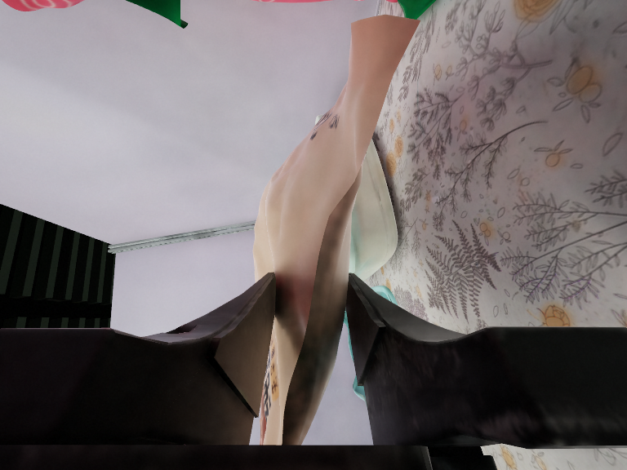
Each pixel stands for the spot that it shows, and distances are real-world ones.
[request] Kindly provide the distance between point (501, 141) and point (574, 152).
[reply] 0.053 m
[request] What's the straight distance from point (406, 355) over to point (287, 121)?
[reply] 0.596 m
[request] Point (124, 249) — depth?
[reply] 1.024 m
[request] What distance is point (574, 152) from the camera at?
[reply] 0.143 m
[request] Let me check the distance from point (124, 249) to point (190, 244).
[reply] 0.258 m
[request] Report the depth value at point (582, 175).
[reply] 0.141 m
